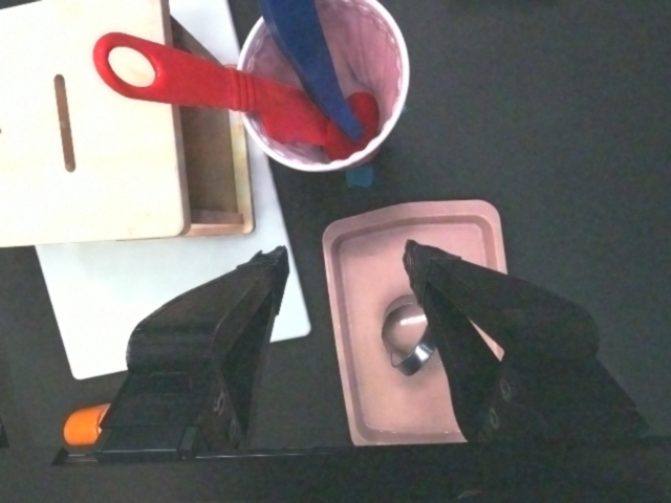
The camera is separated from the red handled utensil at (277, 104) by 20.4 cm.
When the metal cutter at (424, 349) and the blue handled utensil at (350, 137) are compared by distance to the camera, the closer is the metal cutter.
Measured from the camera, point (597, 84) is 25.4 cm away.
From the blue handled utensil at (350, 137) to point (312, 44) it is 7.9 cm.
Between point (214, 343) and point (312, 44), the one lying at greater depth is point (312, 44).
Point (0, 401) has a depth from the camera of 38.2 cm.
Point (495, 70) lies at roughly 26.5 cm from the camera.
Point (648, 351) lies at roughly 26.5 cm from the camera.
